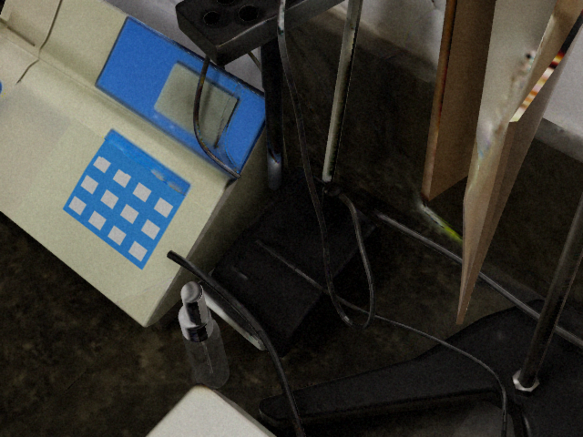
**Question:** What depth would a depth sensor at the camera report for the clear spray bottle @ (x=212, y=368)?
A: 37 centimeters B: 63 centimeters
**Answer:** B

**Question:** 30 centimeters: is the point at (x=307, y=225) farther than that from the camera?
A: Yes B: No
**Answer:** A

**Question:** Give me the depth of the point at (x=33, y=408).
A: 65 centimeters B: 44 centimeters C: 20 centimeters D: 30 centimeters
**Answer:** A

